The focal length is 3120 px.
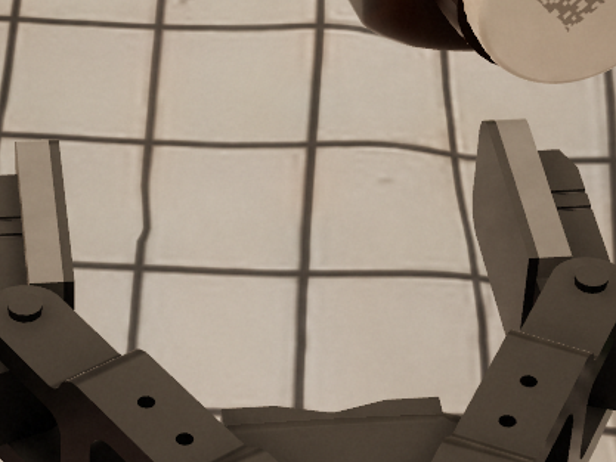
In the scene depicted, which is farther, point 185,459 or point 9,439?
point 9,439

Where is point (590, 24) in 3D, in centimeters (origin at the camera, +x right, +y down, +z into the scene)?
(5.0, -3.7, 55.9)

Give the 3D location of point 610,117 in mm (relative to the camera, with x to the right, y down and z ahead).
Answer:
(77, -29, 789)

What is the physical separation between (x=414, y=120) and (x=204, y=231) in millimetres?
69

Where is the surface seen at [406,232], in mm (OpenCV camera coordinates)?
(24, 0, 751)

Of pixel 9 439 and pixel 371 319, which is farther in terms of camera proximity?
pixel 371 319

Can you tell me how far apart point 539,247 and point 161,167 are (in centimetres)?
30.9

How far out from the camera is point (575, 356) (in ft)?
1.439

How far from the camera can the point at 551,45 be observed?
1.834ft

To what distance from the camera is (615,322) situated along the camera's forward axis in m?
0.452

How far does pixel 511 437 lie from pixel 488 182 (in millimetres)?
75

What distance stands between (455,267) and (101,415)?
323 mm

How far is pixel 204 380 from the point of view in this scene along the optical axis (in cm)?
71.0

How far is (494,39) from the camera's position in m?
0.554

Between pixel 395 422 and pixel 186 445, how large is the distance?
0.101 feet

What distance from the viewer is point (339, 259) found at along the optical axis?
0.743 m

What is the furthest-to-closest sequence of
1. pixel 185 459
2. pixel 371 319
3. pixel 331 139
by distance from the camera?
1. pixel 331 139
2. pixel 371 319
3. pixel 185 459

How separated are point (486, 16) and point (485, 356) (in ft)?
0.597

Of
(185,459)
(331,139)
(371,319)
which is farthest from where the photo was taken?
(331,139)

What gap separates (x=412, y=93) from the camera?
79.3 centimetres

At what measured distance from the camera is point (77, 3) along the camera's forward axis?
32.11 inches

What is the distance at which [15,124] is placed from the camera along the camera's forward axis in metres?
0.776
